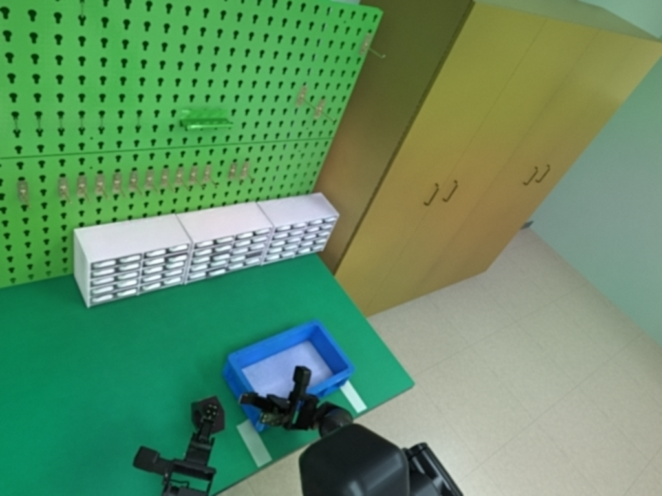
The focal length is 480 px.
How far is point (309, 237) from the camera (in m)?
2.02
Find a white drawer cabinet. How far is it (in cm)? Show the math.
Pixel: (141, 243)
Endpoints: (126, 220), (138, 294)
Size in the image = sqrt((138 - 126)^2 + (294 - 220)^2) = 75 px
True size ≈ 26.1 cm
Distance = focal length * true size / size in the image = 480 * 26.1 / 75 = 167.0 cm
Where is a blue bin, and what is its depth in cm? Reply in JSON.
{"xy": [319, 340], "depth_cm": 173.2}
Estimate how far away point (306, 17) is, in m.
1.44
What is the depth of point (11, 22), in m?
1.03
